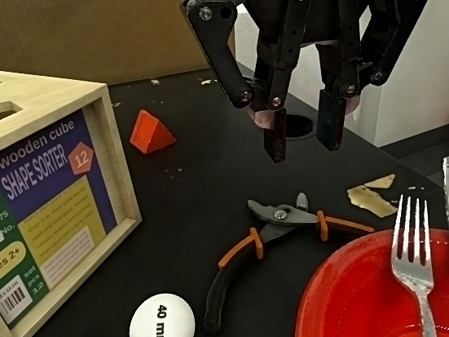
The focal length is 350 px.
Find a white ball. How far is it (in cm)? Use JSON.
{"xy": [153, 327], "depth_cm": 20.3}
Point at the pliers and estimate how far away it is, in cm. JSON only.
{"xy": [275, 216], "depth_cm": 31.5}
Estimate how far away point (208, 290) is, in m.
0.267
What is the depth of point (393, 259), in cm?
22.2
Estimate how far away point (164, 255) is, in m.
0.299
